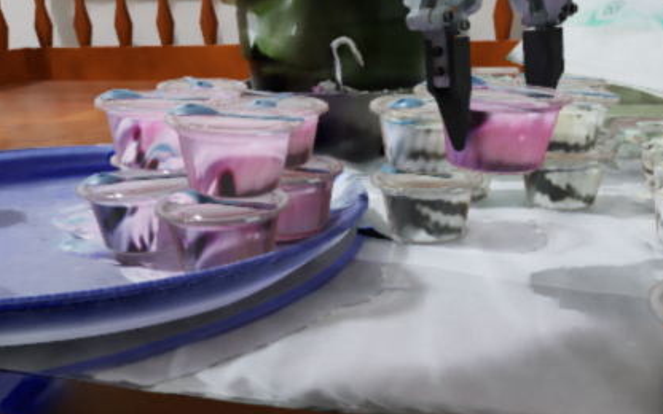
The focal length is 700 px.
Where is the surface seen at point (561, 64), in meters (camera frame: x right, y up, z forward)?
(0.137, 0.085, 0.412)

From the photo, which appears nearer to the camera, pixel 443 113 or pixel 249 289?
pixel 443 113

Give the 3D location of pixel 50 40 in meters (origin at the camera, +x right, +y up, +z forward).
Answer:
(-0.687, 0.407, 1.733)

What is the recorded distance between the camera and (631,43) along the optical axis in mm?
670

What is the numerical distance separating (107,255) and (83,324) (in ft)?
0.464

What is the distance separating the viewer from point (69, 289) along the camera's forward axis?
0.418m

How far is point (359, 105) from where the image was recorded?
2.129ft

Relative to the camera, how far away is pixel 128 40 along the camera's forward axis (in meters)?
1.669

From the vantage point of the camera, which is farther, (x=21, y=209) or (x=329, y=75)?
(x=329, y=75)

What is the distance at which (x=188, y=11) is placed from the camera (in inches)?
68.62

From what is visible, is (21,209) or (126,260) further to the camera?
(21,209)

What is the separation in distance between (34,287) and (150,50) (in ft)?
4.326

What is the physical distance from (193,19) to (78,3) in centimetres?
26.6

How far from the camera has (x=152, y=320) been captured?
368 mm

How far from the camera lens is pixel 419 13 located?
0.345 meters

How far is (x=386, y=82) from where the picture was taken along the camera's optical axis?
657 millimetres

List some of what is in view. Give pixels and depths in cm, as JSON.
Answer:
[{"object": "pink dessert cup", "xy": [509, 117], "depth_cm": 36.3}]

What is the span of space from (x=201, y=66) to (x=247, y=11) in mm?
991
